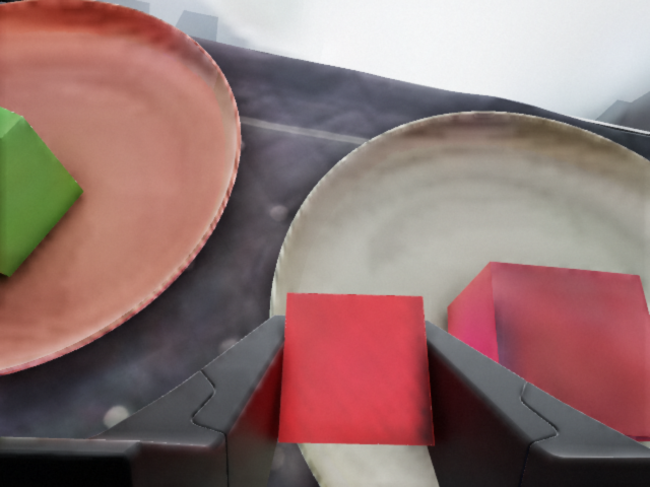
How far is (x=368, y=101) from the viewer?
0.24m

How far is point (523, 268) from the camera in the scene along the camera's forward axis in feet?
0.46

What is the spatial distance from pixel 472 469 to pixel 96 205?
195 millimetres

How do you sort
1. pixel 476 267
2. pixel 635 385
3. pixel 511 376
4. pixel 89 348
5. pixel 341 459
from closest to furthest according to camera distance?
pixel 511 376, pixel 635 385, pixel 341 459, pixel 89 348, pixel 476 267

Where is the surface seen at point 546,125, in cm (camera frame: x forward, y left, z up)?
(20.4, -10.5, 5.6)

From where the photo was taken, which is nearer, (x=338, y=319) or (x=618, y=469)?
(x=618, y=469)

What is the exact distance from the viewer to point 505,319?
13.3 centimetres

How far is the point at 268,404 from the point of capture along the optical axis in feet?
0.26

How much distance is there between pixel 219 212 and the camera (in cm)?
17.6

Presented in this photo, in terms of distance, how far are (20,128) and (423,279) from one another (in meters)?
0.17

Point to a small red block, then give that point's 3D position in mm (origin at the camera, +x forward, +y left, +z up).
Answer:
[345,351], at (89, -4, -22)

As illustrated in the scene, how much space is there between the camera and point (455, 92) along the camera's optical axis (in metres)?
0.24

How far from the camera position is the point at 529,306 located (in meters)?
0.14

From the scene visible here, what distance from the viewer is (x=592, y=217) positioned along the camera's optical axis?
207 millimetres

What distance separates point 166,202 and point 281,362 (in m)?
0.14

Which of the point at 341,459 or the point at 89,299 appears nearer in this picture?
the point at 341,459

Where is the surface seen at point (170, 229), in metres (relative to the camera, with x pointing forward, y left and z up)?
(0.198, 0.071, 0.006)

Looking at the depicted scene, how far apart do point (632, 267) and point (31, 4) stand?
329 millimetres
